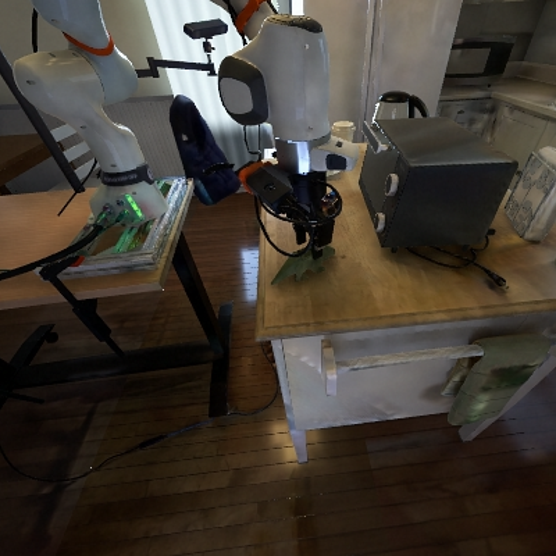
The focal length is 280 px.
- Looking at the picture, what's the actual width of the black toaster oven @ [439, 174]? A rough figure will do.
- Roughly 15 inches.
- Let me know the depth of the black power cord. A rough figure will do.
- It's roughly 22 inches from the lens.
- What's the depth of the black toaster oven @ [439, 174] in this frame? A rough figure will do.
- The depth is 20 inches.
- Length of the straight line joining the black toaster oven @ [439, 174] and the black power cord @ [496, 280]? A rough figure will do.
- Around 9 inches.
